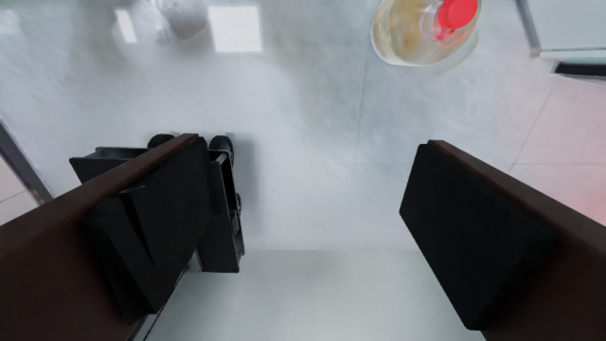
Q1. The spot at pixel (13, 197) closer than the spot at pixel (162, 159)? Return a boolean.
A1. false

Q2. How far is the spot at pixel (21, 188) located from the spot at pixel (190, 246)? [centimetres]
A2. I get 167.9 cm.

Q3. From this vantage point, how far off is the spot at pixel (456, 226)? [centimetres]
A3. I'd say 4.3 cm.

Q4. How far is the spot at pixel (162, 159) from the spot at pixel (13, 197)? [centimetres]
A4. Roughly 167.1 cm.

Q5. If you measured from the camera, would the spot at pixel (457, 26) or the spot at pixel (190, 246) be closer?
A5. The spot at pixel (190, 246) sits closer.

